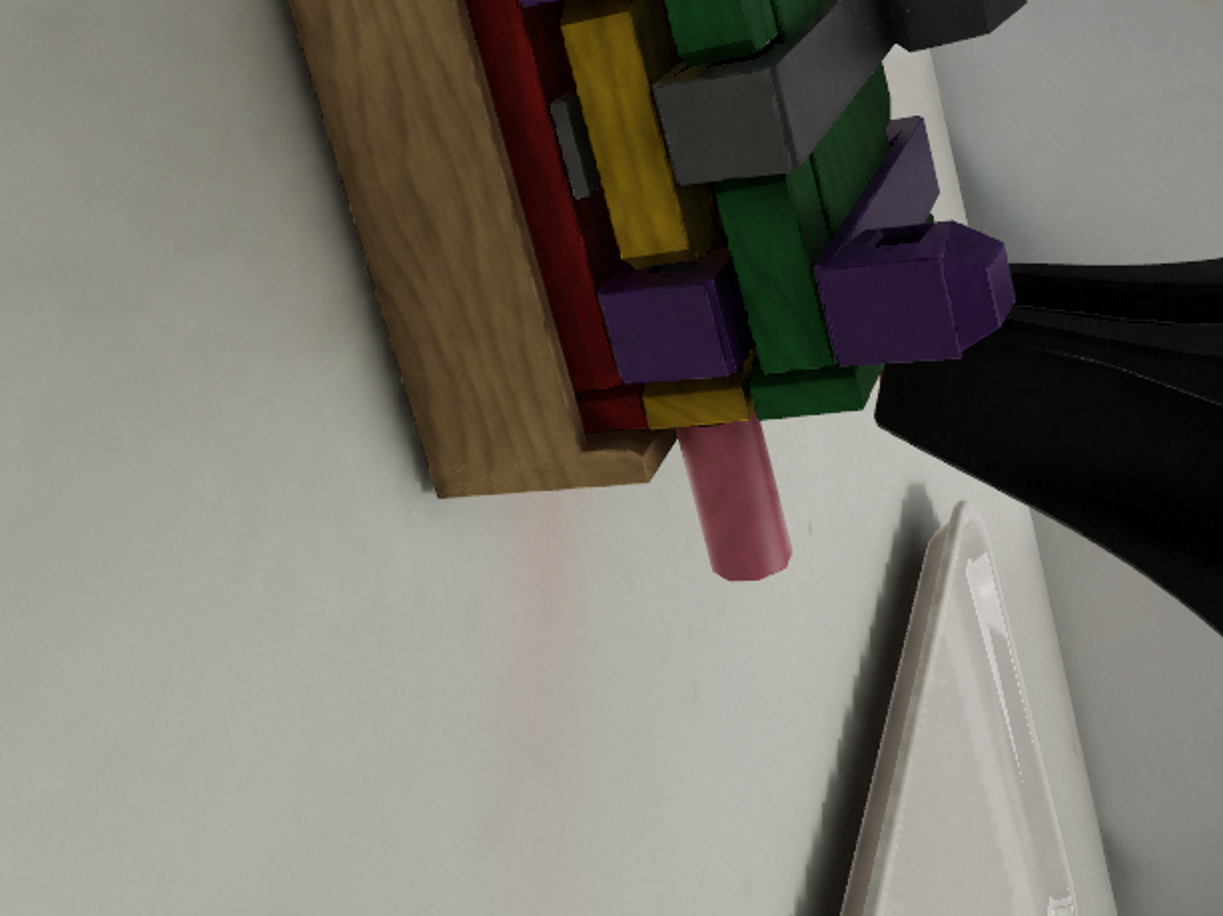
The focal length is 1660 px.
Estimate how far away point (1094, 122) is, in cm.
62.7
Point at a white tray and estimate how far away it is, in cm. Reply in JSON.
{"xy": [984, 869], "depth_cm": 50.7}
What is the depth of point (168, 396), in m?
0.198
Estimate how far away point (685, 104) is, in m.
0.212
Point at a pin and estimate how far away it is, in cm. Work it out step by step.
Location: (713, 463)
Opposite edges: (696, 509), (777, 488)
Span in the image = √((777 - 696)² + (509 - 488)²) = 84 px
Actual span ≈ 1.2 cm
Depth = focal length × actual span / span in the image = 1660 × 1.2 / 84 = 23.7 cm
